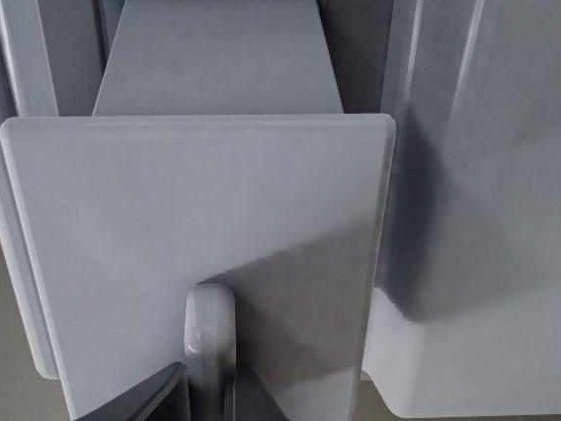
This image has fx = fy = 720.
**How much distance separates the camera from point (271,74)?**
11.0 centimeters

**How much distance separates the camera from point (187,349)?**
9.6 centimeters

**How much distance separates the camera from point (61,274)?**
10.0 centimeters

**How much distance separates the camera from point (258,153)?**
8.9 centimeters

